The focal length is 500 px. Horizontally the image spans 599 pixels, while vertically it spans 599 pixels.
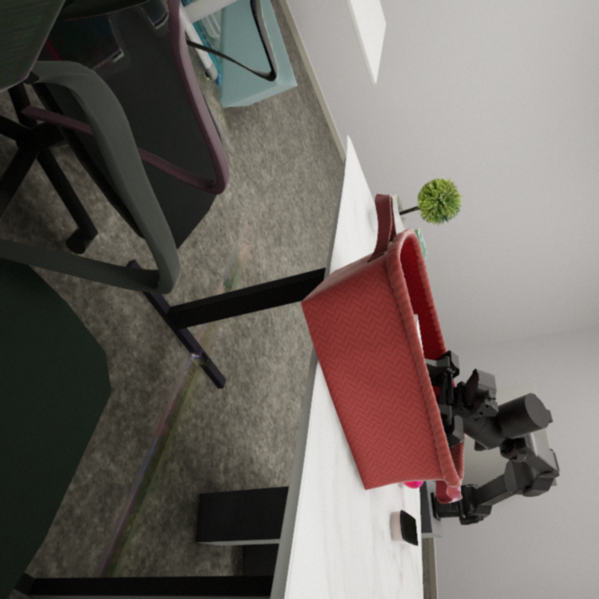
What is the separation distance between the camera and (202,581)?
2.812 feet

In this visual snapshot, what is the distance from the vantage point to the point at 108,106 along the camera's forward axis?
51.0 cm

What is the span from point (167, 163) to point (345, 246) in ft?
1.375

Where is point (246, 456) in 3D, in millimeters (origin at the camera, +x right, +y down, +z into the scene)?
(-200, 596, 1893)

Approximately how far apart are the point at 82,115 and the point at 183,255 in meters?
0.970

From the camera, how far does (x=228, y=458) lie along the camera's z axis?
1775mm

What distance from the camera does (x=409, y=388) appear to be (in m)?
0.732

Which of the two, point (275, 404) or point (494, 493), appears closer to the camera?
point (494, 493)

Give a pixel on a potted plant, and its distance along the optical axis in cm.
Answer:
(439, 208), 128.9 cm

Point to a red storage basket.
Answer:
[395,384]

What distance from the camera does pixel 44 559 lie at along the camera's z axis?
3.484 ft

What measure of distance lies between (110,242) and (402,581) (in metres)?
1.143

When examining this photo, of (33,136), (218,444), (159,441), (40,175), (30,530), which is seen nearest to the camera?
(30,530)

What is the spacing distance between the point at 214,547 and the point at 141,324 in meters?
0.752

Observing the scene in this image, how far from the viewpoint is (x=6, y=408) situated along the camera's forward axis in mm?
599

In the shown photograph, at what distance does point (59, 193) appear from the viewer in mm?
1202

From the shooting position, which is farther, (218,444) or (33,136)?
(218,444)

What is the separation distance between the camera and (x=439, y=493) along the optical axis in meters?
0.870

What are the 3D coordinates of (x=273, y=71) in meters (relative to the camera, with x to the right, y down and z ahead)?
(-0.063, -0.549, 1.202)
